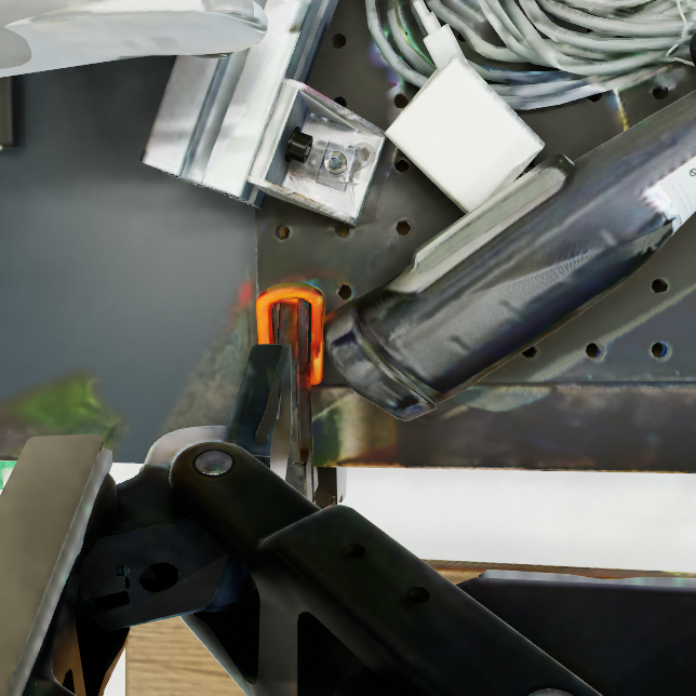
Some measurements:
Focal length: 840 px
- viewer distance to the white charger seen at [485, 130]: 30.6 cm
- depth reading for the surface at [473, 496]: 110.6 cm
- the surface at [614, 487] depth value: 109.1 cm
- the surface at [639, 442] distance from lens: 34.7 cm
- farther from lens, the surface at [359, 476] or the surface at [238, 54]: the surface at [359, 476]
